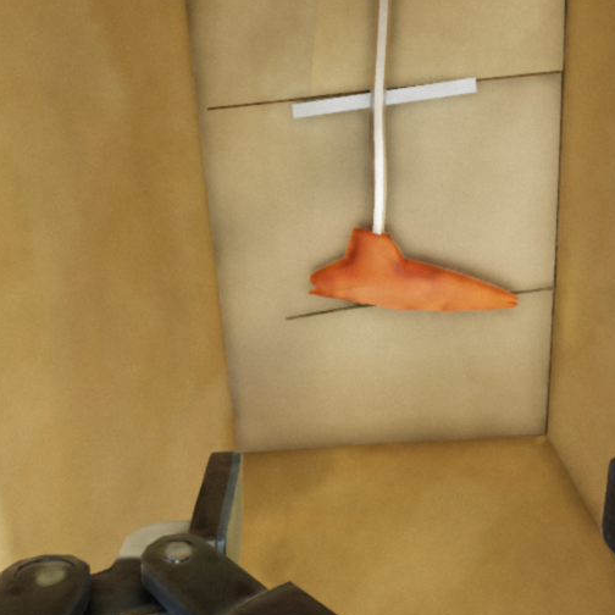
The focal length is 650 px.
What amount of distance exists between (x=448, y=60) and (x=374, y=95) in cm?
4.5

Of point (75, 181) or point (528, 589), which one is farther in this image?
point (528, 589)

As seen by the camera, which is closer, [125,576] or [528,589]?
[125,576]

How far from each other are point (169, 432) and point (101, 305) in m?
0.09

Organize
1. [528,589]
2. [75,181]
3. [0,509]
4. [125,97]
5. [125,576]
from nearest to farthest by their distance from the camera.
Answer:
[125,576], [0,509], [75,181], [125,97], [528,589]

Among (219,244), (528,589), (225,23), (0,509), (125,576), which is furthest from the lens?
(219,244)

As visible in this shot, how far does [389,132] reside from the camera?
0.37m

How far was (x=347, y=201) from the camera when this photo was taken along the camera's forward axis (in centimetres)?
38.3

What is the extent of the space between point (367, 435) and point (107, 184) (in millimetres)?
268

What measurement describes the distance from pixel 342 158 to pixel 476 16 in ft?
0.34

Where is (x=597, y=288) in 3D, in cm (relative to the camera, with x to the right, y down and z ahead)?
(14.3, -0.9, 32.2)

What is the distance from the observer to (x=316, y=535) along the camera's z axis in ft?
1.17

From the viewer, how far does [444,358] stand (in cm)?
41.3

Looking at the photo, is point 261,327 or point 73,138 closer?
point 73,138

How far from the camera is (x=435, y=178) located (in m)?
0.38

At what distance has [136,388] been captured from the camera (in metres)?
0.25

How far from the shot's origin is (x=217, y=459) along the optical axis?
14.3 cm

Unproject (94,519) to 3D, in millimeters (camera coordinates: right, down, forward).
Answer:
(-66, 66, 205)

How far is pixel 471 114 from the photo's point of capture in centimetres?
36.3

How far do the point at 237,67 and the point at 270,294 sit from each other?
134 mm

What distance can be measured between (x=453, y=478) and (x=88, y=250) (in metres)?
0.27

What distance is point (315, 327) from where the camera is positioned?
1.345ft

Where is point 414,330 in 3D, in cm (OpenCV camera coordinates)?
(6.7, 1.4, 40.8)
